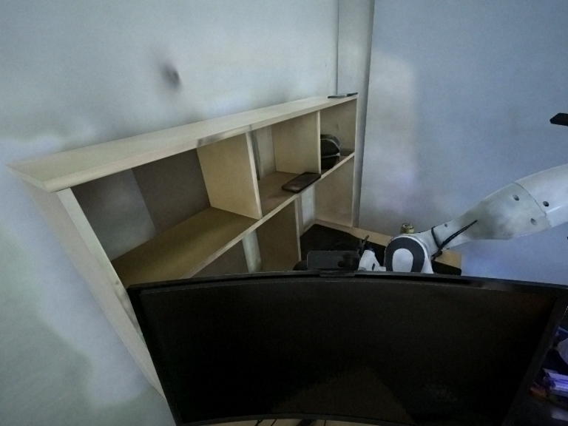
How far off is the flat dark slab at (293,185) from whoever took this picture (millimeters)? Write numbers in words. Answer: Nine hundred twenty-eight millimetres.
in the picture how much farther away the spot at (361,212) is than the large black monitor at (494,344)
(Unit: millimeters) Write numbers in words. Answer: One thousand four hundred fourteen millimetres.
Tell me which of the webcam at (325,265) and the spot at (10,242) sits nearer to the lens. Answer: The webcam at (325,265).
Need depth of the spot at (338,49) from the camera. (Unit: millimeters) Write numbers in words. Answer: One thousand five hundred nine millimetres.
